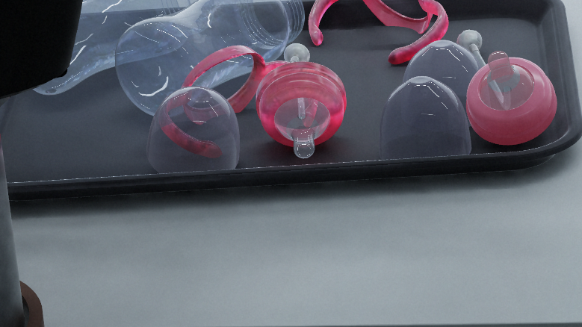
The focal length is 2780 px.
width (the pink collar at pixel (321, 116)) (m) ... 0.06
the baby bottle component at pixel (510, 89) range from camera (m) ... 1.81
